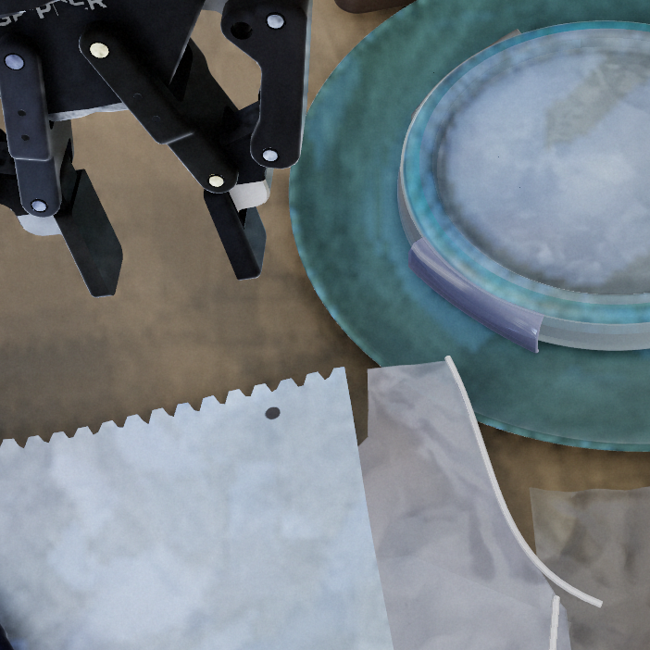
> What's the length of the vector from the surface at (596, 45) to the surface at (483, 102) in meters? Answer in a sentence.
In the real scene, the surface at (596, 45) and the surface at (483, 102) are separated by 0.057 metres, point to point.
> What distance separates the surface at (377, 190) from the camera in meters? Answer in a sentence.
From the viewpoint of this photo, the surface at (377, 190) is 0.723 metres away.
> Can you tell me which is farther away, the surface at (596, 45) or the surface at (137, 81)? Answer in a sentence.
From the camera's viewpoint, the farther of the surface at (596, 45) and the surface at (137, 81) is the surface at (596, 45).
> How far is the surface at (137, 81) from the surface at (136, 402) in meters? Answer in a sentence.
Taking depth into account, the surface at (137, 81) and the surface at (136, 402) are 0.210 metres apart.
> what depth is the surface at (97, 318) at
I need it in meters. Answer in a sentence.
The depth at the surface at (97, 318) is 0.701 metres.
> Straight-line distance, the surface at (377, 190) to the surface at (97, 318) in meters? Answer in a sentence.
From the surface at (377, 190) to the surface at (97, 318) it is 0.125 metres.
